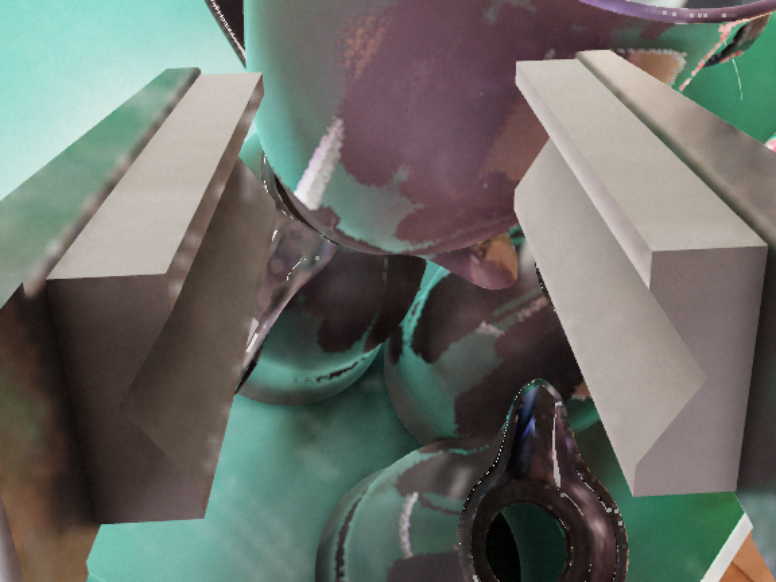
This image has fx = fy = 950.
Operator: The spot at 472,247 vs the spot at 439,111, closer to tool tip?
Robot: That would be the spot at 439,111.
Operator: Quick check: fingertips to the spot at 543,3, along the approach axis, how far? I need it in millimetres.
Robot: Around 63 millimetres forward.
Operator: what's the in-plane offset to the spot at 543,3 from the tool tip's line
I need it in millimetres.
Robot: Jog 29 millimetres to the right and 8 millimetres up.
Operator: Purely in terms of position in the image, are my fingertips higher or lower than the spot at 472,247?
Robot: In the image, the fingertips appear higher than the spot at 472,247.
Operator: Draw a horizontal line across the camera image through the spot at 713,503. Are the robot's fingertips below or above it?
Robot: The robot's fingertips appear above the spot at 713,503 in the camera image.
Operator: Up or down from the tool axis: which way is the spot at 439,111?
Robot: To aim directly at the spot at 439,111, the end effector must shift, in its own frame, down.
